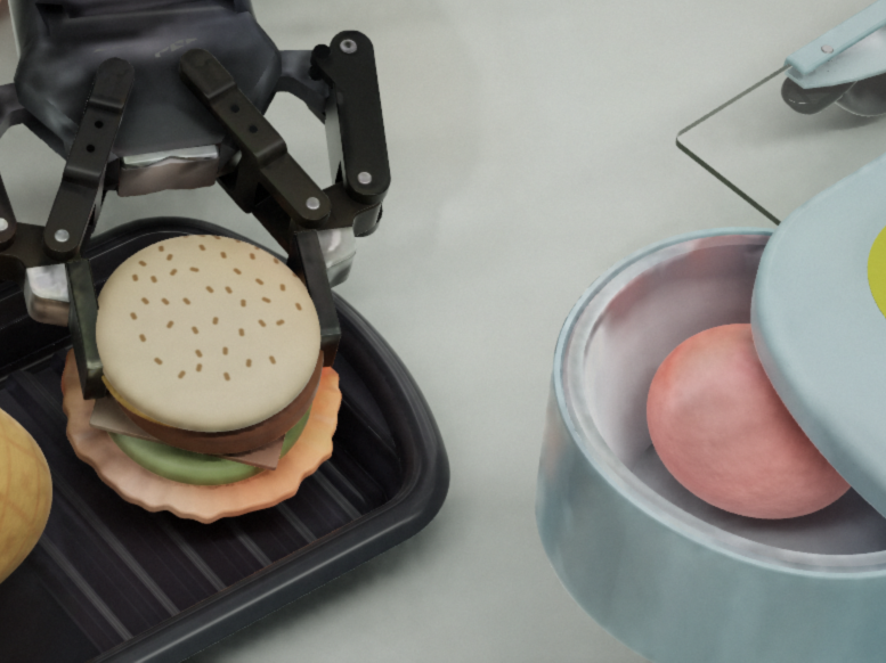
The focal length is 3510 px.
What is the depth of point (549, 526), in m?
0.90
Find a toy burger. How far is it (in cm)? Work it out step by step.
Position in the image: (222, 307)
Opposite edges: (147, 247), (240, 514)
Size in the image = √((240 - 147)² + (514 - 247)²) = 283 px
Real size ≈ 8.5 cm
Distance = focal length × real size / size in the image = 3510 × 8.5 / 283 = 105.4 cm
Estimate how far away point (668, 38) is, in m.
1.26
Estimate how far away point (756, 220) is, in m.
1.20
